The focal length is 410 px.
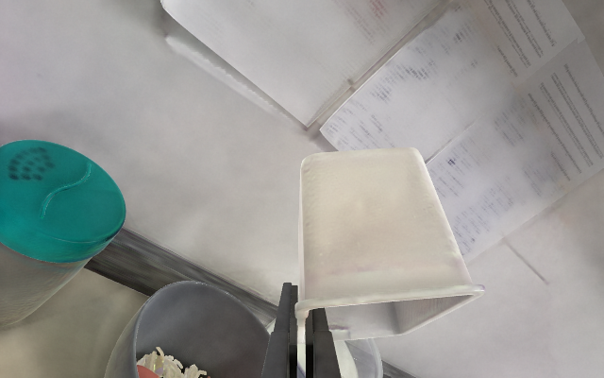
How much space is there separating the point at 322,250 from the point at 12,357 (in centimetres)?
25.6

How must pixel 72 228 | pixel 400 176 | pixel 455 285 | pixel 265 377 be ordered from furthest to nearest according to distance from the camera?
pixel 72 228, pixel 400 176, pixel 455 285, pixel 265 377

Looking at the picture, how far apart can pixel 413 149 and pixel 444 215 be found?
0.037 metres

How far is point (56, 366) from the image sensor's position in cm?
29.9

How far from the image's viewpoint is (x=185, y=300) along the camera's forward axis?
1.138ft

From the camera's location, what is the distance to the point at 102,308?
14.08 inches

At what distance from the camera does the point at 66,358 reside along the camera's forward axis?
308mm

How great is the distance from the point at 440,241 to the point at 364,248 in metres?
0.032

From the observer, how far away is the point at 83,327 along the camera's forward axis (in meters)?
0.334

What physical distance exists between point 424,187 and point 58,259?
0.708 feet

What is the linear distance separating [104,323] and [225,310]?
0.103m

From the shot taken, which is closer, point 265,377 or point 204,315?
point 265,377

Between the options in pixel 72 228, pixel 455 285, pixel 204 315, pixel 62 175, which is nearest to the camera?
pixel 455 285

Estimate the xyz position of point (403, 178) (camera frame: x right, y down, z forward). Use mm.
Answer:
(47, -5, 187)

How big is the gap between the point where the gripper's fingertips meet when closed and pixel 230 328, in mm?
190

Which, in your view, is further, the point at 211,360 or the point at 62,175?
the point at 211,360

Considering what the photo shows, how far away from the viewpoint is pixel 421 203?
18.0cm

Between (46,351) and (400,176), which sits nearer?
(400,176)

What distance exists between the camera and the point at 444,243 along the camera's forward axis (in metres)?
0.170

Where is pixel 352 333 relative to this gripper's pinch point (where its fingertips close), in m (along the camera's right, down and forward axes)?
(0.035, 0.042, 0.069)

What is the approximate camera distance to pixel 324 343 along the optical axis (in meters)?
0.149

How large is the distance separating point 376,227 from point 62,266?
20.3cm

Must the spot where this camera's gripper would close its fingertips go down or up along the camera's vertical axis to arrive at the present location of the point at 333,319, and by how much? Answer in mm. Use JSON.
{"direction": "down", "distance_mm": 34}

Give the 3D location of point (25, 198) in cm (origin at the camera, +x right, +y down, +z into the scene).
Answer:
(-16.0, 0.6, 23.5)

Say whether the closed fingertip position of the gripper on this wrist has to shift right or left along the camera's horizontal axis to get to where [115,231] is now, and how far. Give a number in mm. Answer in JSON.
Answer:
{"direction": "left", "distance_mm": 124}

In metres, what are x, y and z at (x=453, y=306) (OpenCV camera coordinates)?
(0.069, 0.054, 0.185)

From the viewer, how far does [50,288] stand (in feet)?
0.887
